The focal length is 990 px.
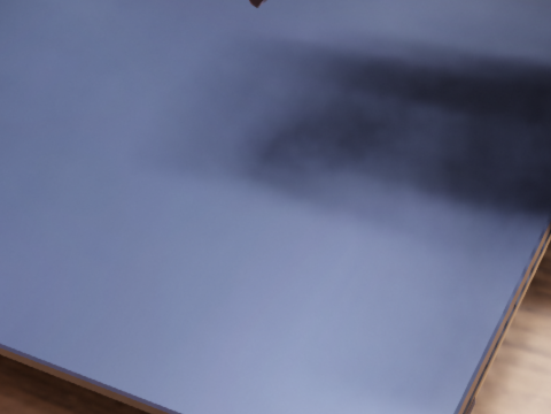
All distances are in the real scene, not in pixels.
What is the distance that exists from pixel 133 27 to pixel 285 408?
0.579 ft

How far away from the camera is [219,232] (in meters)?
0.268

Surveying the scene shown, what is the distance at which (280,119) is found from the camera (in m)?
0.301

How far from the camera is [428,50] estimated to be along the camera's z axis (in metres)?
0.317

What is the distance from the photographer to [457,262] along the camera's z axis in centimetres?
24.7

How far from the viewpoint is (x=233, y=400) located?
227mm

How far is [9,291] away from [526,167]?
0.465ft

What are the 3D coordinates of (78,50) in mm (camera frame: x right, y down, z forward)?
(-67, -54, 346)

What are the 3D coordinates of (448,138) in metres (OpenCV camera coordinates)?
(0.050, -0.020, 0.283)

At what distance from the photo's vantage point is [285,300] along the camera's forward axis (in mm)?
247

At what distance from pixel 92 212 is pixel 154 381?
0.066 meters

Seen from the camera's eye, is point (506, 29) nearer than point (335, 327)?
No

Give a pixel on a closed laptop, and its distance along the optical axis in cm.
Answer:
[396, 108], 29.7 cm

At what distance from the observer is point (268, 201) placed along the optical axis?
0.275m

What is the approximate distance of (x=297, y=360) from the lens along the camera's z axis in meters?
0.232

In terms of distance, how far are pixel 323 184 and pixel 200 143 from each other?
0.044 m

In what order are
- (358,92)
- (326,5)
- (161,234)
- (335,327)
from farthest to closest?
(326,5) → (358,92) → (161,234) → (335,327)

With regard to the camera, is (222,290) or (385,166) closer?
(222,290)
